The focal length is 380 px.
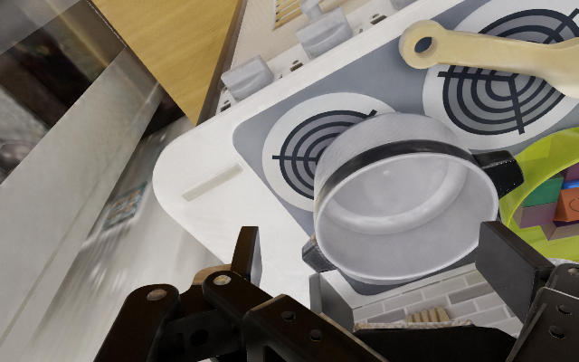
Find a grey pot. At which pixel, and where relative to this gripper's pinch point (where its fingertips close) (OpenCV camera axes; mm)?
[396,210], offset (63, 4, 166)

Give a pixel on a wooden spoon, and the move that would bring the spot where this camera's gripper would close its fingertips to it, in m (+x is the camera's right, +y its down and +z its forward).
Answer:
(560, 55), offset (0.137, -0.100, 0.068)

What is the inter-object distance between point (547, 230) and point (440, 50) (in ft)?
0.645

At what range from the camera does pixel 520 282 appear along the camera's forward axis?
124mm

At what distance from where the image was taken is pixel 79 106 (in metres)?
0.720

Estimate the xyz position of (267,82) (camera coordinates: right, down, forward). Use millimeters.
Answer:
(-18, -79, 306)

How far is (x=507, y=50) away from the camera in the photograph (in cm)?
23.4

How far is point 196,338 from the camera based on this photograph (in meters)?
0.108

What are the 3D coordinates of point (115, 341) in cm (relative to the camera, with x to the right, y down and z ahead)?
(-3.9, 3.6, 8.6)

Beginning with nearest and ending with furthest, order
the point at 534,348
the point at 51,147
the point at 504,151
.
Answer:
the point at 534,348
the point at 504,151
the point at 51,147

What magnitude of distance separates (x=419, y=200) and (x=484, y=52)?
13.4 cm

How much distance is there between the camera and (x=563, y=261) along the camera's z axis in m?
0.123

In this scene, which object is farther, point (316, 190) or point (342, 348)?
point (316, 190)

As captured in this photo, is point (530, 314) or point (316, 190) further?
point (316, 190)

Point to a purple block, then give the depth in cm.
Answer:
(521,216), 30.4 cm

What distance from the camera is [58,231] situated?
1.901 feet

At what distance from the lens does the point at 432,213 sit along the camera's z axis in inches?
12.85

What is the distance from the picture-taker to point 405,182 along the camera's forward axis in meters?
0.313

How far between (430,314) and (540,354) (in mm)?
337

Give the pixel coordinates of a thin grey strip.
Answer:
(201, 186)
